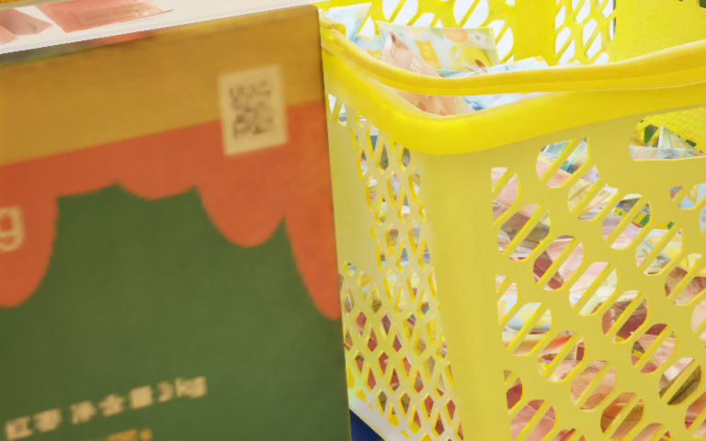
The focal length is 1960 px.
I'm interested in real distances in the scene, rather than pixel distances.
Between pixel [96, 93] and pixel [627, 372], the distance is 28.6 cm.
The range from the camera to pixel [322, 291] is 97.0 cm.
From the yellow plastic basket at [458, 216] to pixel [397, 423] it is 25.1 cm.
